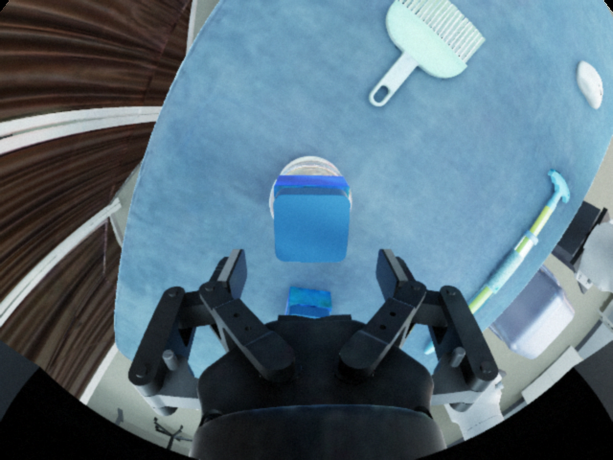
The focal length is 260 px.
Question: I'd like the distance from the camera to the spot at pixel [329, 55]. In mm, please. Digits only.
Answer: 248

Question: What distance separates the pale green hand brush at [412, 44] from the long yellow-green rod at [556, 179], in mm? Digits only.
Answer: 327

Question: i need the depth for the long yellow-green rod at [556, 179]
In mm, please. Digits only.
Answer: 282

